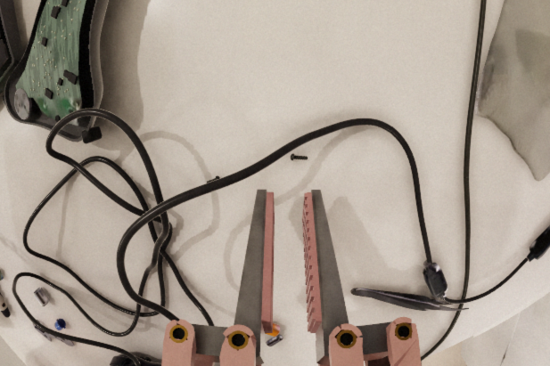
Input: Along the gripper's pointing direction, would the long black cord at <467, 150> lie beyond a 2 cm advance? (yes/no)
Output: yes
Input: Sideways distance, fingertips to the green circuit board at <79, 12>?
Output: left by 10.8 cm
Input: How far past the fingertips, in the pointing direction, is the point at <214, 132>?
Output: around 4.3 cm
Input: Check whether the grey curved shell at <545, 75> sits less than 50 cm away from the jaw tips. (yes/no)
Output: yes
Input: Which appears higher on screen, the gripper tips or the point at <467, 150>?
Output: the point at <467, 150>
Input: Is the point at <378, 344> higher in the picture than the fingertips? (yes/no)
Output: no
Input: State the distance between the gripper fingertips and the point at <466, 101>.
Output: around 12.6 cm
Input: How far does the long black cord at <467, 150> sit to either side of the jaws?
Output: right by 11.2 cm
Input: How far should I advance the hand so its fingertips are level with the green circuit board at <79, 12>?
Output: around 5.1 cm
